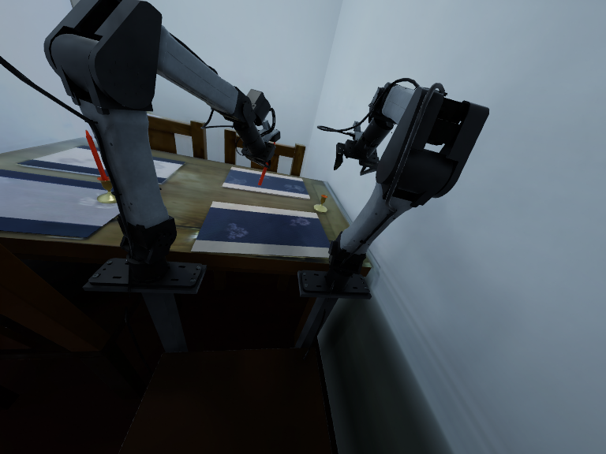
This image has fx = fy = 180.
- Estimate the distance between the camera and point (102, 344).
A. 80.3 cm
B. 53.2 cm
C. 35.2 cm
D. 23.3 cm
- B.
- Need depth of the red candle @ (102, 173) from the camera.
A. 31.9 cm
B. 57.0 cm
C. 181.9 cm
D. 101.8 cm
- B.
- How far is the blue placemat @ (254, 221) from the white placemat @ (76, 157)?
A. 286.0 cm
B. 84.3 cm
C. 155.3 cm
D. 45.8 cm
- B.
- Compute the depth of the white placemat @ (76, 157) in camera coordinates.
A. 78.9 cm
B. 159.1 cm
- A.
- Range to the blue placemat @ (254, 221)?
A. 33.2 cm
B. 70.1 cm
- B.
- which one closer to camera, point (143, 164) or point (102, 203)?
A. point (143, 164)
B. point (102, 203)
- A.
- Less than 50 cm between the lens and point (104, 402)?
A. Yes
B. No
- B.
